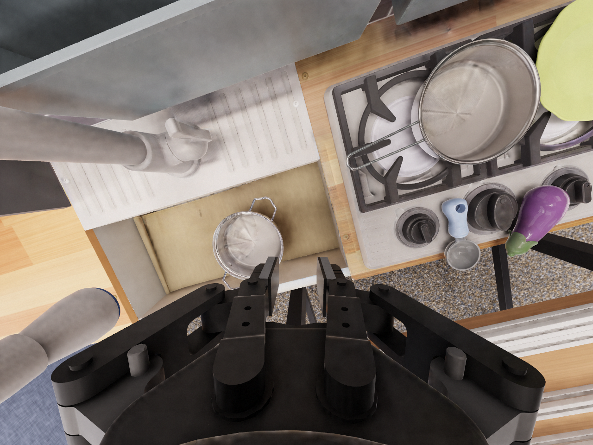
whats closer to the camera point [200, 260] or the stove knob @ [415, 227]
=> Looks like the stove knob @ [415, 227].
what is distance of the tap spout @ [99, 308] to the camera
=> It's roughly 14.8 centimetres from the lens.
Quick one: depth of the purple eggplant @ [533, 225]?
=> I'd estimate 23.4 centimetres.
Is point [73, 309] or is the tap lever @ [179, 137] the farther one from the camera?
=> My answer is the tap lever @ [179, 137].
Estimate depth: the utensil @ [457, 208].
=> 25.5 centimetres or so.
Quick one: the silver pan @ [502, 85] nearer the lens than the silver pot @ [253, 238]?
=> Yes
